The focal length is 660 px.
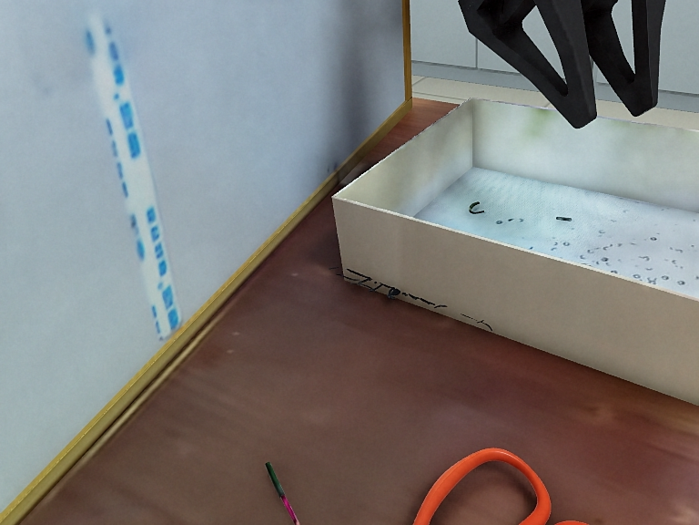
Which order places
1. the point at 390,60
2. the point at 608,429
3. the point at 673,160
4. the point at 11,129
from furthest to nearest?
the point at 390,60, the point at 673,160, the point at 608,429, the point at 11,129

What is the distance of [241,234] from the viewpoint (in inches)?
15.30

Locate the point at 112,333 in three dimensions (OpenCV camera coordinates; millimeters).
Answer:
(-109, 32, 303)

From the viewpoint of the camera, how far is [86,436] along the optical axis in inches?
11.65

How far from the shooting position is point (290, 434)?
294mm

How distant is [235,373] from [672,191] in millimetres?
284

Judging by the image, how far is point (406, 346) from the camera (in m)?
0.334

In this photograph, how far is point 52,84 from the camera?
247 millimetres

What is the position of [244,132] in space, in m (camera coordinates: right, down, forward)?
(-0.059, -0.073, 0.370)

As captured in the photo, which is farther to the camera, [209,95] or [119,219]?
[209,95]

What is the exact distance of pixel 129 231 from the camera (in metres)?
0.301

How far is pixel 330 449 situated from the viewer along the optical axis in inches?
11.21

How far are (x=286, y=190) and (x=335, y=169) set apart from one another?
0.071 m

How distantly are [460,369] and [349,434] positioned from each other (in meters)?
0.064

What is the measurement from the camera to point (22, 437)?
26.6cm

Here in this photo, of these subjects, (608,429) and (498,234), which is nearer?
(608,429)

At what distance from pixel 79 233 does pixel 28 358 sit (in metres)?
0.054
